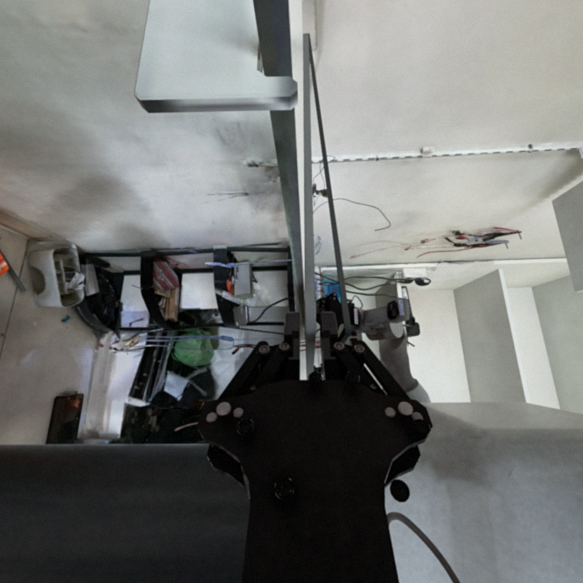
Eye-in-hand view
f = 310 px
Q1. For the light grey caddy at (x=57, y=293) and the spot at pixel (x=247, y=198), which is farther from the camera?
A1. The light grey caddy at (x=57, y=293).

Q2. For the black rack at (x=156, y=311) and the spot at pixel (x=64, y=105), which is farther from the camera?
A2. The black rack at (x=156, y=311).

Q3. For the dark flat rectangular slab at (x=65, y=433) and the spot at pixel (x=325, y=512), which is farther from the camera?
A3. The dark flat rectangular slab at (x=65, y=433).

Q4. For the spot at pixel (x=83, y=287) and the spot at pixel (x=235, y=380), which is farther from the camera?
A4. The spot at pixel (x=83, y=287).

